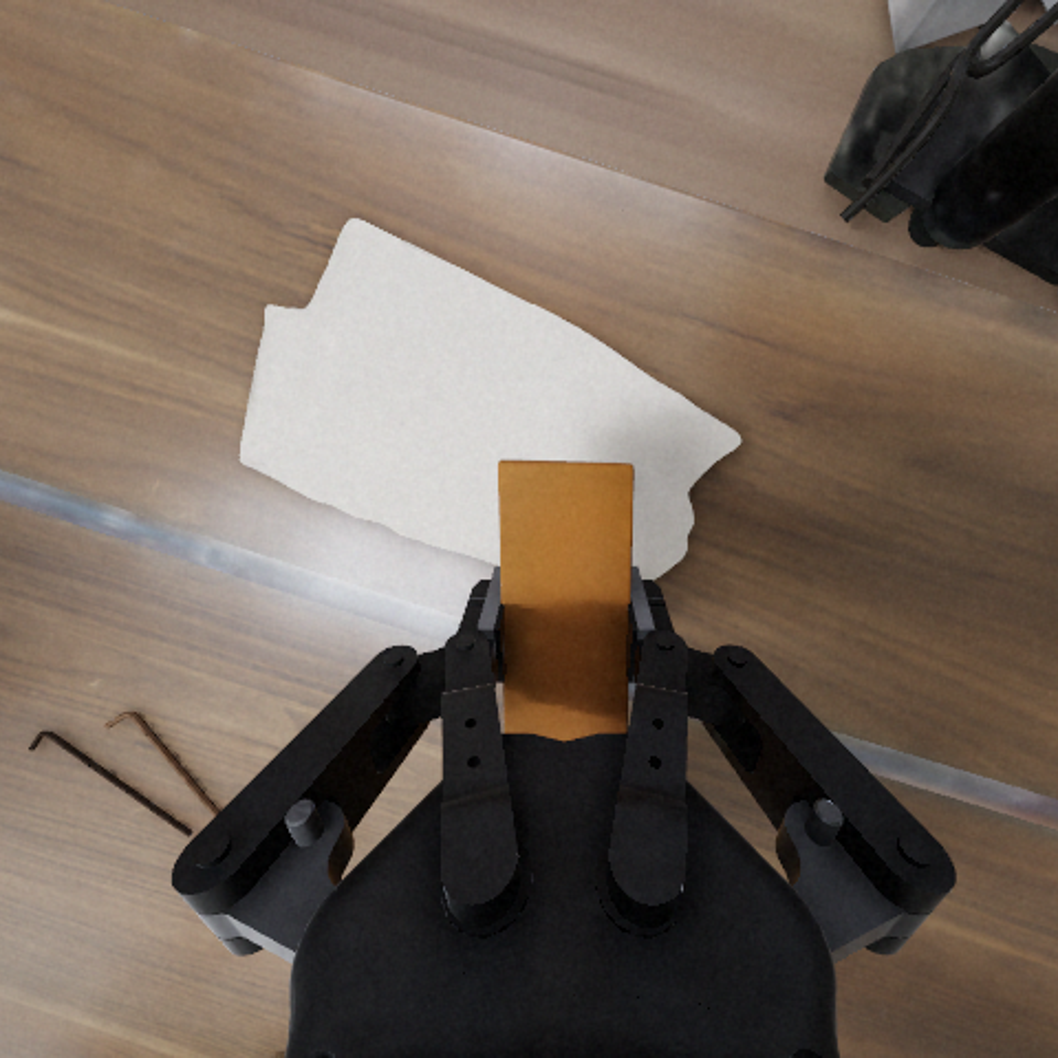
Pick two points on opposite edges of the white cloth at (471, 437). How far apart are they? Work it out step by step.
True span ≈ 14.3 cm
Endpoints: (421, 539), (537, 306)
Span in pixels = √((537 − 421)² + (539 − 306)²) = 260 px
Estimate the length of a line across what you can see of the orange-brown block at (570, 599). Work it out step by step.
True span ≈ 4.1 cm
Endpoints: (500, 599), (629, 599)
Span in pixels = 629 − 500 = 129 px
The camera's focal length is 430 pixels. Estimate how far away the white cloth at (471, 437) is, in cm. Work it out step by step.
Distance from the camera = focal length × true span / span in pixels = 430 × 14.3 / 260 = 23.6 cm
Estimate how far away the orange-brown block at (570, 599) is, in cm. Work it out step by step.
Distance from the camera = focal length × true span / span in pixels = 430 × 4.1 / 129 = 13.7 cm
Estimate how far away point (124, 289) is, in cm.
24.3
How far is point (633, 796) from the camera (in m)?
0.077
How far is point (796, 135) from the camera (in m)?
0.266
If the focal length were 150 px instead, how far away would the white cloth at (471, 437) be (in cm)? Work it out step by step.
Distance from the camera = focal length × true span / span in pixels = 150 × 14.3 / 260 = 8.2 cm
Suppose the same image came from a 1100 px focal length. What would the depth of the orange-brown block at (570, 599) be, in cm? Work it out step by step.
Distance from the camera = focal length × true span / span in pixels = 1100 × 4.1 / 129 = 35.0 cm
